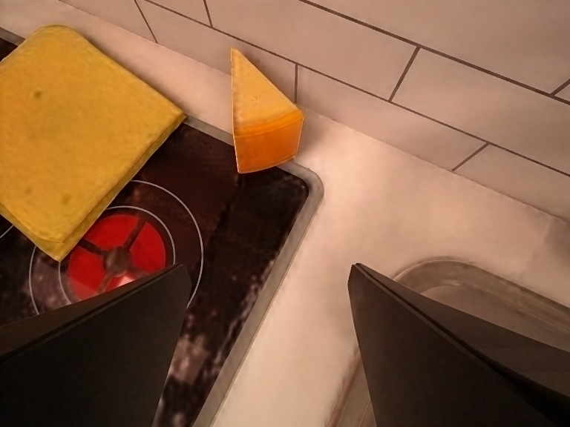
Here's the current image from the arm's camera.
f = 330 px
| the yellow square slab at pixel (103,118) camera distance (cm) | 18.4 |
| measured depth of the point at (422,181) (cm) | 18.8 |
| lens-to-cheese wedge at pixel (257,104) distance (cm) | 15.6 |
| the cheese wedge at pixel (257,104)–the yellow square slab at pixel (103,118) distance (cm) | 9.4 |
